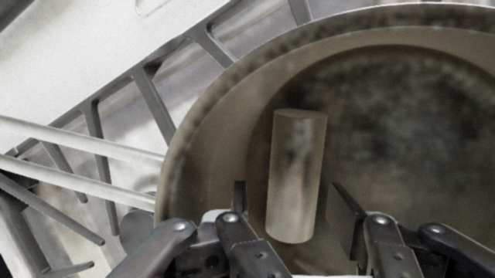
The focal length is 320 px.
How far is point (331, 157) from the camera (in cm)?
19.9
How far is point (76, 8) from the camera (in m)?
0.307
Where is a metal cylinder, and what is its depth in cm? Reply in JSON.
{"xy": [297, 180], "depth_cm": 18.0}
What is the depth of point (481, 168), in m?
0.170
